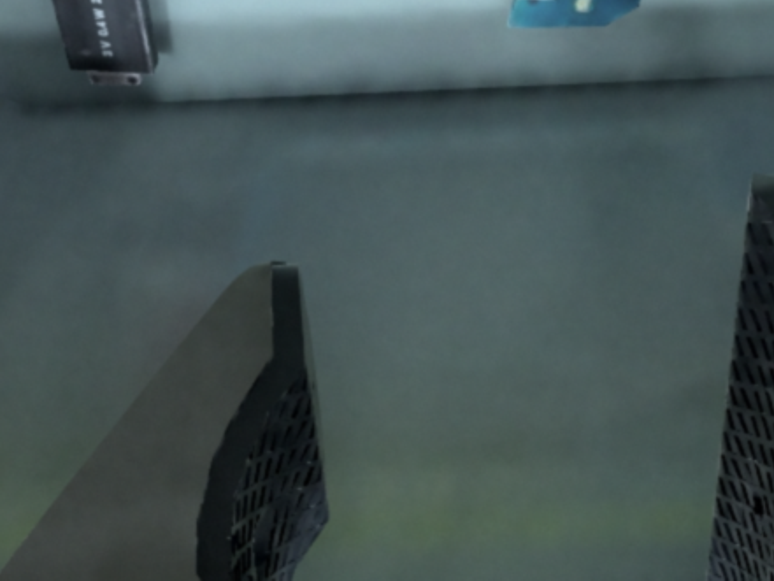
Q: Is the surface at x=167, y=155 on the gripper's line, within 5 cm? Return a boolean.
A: false
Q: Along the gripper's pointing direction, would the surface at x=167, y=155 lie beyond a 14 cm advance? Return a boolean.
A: false
